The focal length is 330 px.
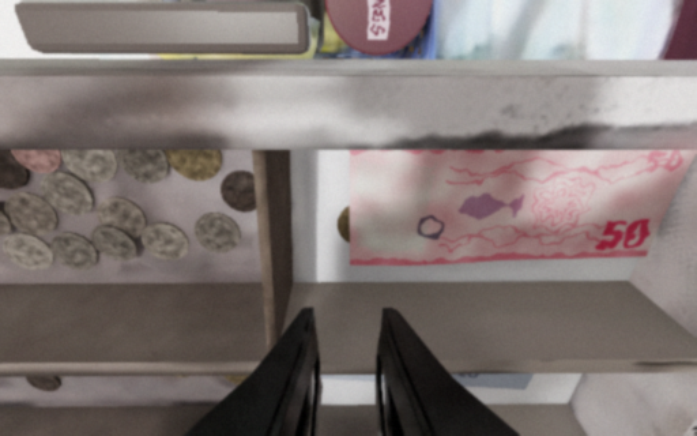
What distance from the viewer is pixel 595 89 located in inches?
3.49

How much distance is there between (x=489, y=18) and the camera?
0.740 ft

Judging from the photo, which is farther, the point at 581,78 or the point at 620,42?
the point at 620,42

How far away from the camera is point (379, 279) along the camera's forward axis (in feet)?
0.622

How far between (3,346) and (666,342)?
0.985 feet

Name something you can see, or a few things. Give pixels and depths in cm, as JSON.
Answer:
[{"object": "loose coin", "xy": [64, 192], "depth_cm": 16.1}]

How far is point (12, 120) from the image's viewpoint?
92 mm

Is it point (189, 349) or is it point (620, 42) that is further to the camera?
point (620, 42)

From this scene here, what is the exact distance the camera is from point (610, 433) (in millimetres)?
204

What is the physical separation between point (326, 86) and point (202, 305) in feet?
0.447

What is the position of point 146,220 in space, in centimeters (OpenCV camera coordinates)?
(-10.3, 0.1, 16.9)

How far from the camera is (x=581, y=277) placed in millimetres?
190

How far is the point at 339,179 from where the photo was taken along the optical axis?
16.1 centimetres

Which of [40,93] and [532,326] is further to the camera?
[532,326]

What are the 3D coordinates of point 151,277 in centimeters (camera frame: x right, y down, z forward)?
(-11.1, 3.3, 18.8)

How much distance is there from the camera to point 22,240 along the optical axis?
0.173 meters

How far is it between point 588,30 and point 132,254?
0.965 feet

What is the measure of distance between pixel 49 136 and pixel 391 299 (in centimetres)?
15.1
